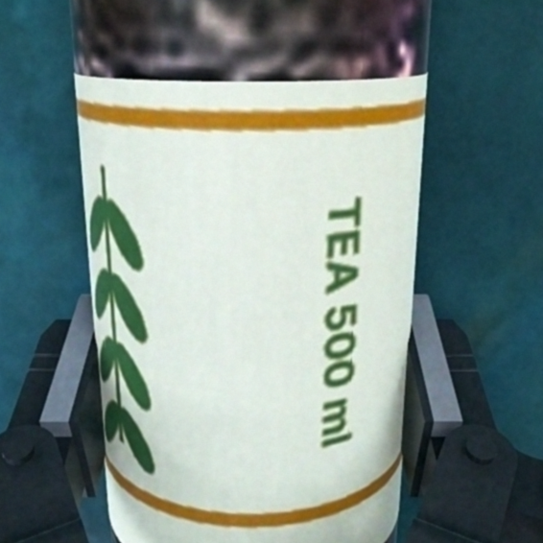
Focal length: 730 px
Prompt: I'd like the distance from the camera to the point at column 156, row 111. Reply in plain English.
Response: The depth of the point at column 156, row 111 is 11.1 cm.

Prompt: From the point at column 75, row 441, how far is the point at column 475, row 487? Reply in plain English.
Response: The estimated distance from the point at column 475, row 487 to the point at column 75, row 441 is 6.9 cm.

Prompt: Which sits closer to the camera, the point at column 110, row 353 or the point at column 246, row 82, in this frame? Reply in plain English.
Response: Between the point at column 110, row 353 and the point at column 246, row 82, the one more in the foreground is the point at column 246, row 82.

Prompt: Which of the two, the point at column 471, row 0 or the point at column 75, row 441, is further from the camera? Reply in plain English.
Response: Of the point at column 471, row 0 and the point at column 75, row 441, the one farther from the camera is the point at column 471, row 0.

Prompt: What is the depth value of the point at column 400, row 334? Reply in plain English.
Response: The camera depth at the point at column 400, row 334 is 13.6 cm.

